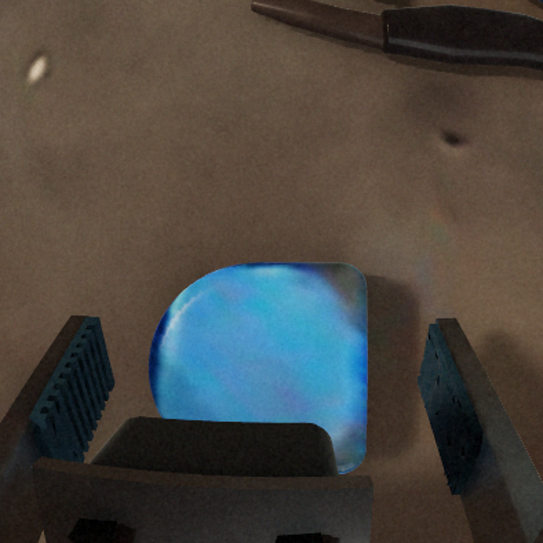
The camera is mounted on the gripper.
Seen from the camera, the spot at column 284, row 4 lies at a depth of 16.6cm.
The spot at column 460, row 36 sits 15.7cm from the camera.
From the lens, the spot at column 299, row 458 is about 4.3cm away.
